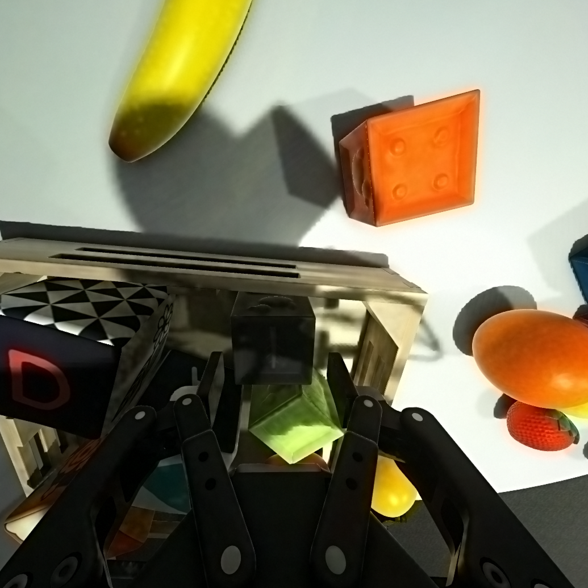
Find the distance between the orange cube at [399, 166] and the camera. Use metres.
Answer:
0.126 m
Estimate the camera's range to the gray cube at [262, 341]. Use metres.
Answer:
0.159 m
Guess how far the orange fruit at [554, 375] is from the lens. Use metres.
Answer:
0.176 m
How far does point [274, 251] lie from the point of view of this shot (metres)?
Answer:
0.189 m
